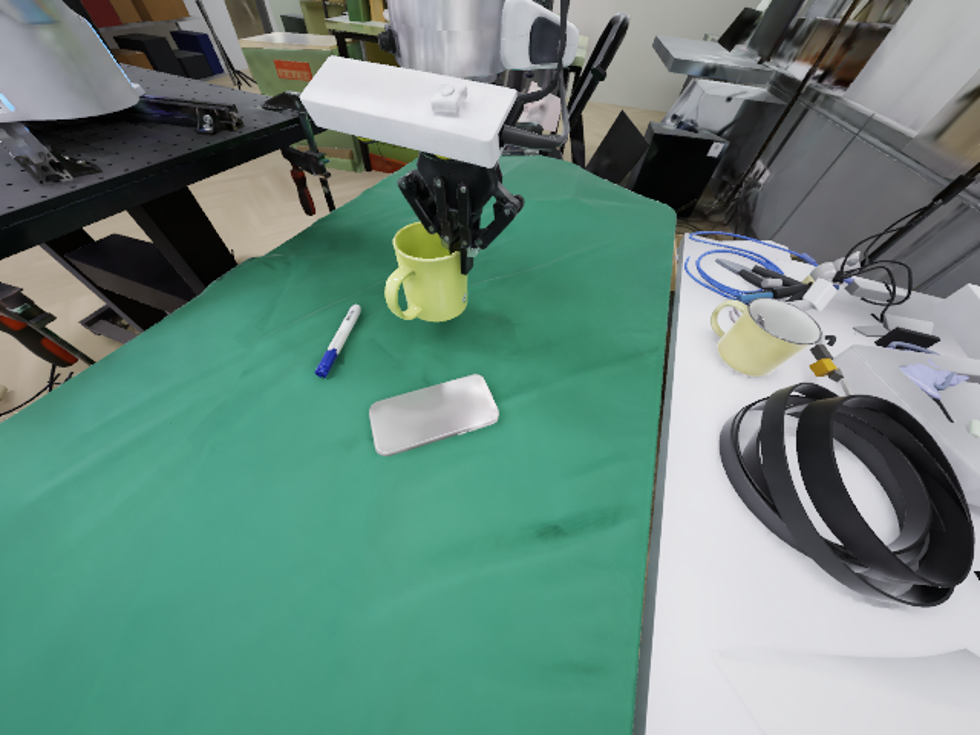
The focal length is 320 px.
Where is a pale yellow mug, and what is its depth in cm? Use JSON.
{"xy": [786, 331], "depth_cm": 49.1}
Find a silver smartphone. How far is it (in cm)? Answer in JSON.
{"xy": [438, 415], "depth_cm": 38.2}
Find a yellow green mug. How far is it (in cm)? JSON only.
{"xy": [417, 262], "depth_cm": 34.8}
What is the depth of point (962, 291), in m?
0.605
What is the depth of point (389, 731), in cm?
23.1
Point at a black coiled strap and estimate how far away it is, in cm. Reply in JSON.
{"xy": [738, 486], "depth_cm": 37.8}
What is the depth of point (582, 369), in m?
0.450
